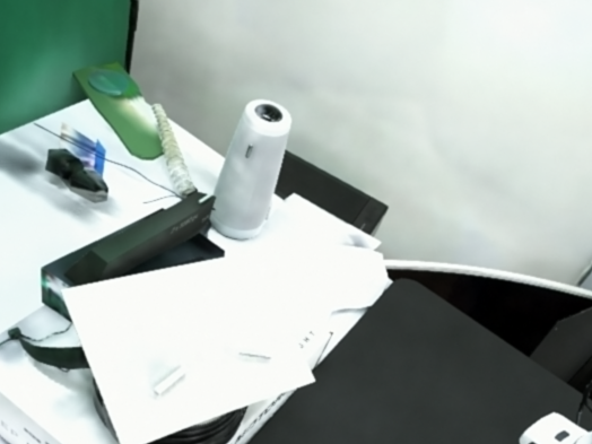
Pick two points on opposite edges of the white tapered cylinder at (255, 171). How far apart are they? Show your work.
Actual size: about 10.1 cm
Edge pixels: (223, 161), (277, 179)
Apparent size = sqrt((277 - 223)^2 + (179 - 161)^2) = 57 px
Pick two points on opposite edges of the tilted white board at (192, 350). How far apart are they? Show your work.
Actual size: about 21.3 cm
Edge pixels: (163, 269), (217, 416)
Apparent size = sqrt((217 - 163)^2 + (416 - 269)^2) = 157 px
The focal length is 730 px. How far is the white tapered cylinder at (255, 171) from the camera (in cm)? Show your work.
Distance = focal length * actual size / apparent size = 730 * 10.1 / 57 = 129.4 cm
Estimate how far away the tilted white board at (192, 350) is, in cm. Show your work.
Distance = focal length * actual size / apparent size = 730 * 21.3 / 157 = 99.0 cm
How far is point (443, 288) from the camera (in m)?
1.906
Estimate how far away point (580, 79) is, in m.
1.802
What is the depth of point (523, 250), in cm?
216.2
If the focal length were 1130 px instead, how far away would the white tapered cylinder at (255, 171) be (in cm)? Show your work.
Distance = focal length * actual size / apparent size = 1130 * 10.1 / 57 = 200.2 cm
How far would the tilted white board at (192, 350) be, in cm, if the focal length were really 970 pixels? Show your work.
Distance = focal length * actual size / apparent size = 970 * 21.3 / 157 = 131.6 cm
